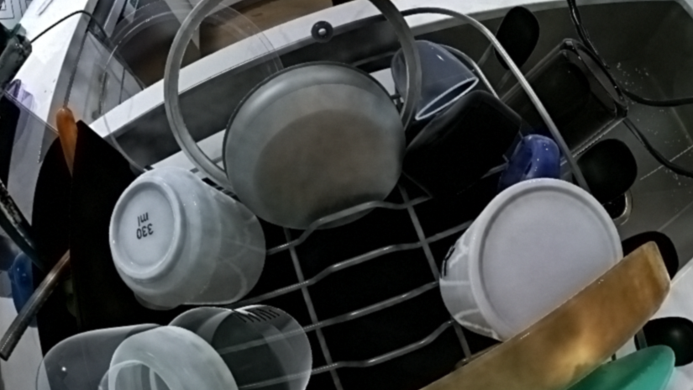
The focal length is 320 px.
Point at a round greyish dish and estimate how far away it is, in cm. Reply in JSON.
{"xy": [328, 150], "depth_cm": 17.9}
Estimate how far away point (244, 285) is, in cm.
19.8
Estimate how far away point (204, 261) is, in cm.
14.6
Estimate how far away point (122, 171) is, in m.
0.20
